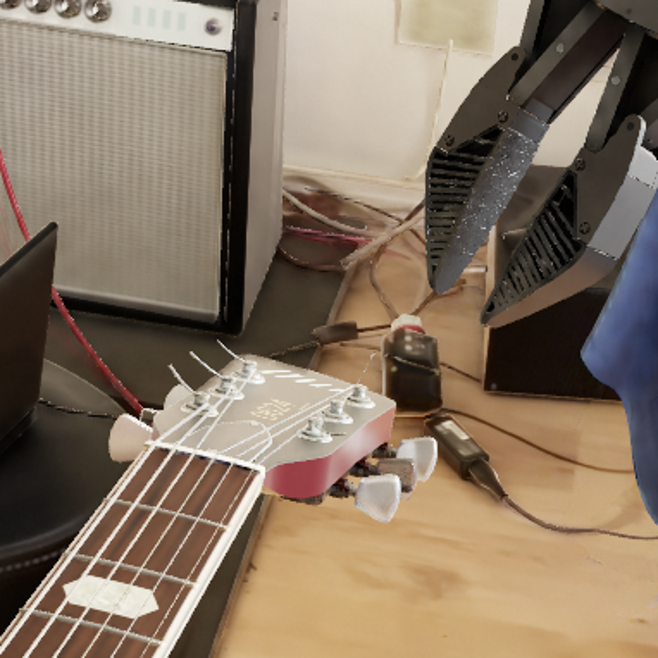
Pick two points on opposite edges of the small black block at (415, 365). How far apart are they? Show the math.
Physical size ≈ 7.1 cm
Edges: (382, 365), (440, 365)
Apparent size = 440 - 382 = 58 px
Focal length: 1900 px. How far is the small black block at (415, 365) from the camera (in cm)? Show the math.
Depth = focal length × physical size / apparent size = 1900 × 7.1 / 58 = 232.6 cm
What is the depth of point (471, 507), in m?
2.119
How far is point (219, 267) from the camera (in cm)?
225.0
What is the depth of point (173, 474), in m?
0.643
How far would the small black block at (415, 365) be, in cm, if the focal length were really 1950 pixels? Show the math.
Depth = focal length × physical size / apparent size = 1950 × 7.1 / 58 = 238.7 cm
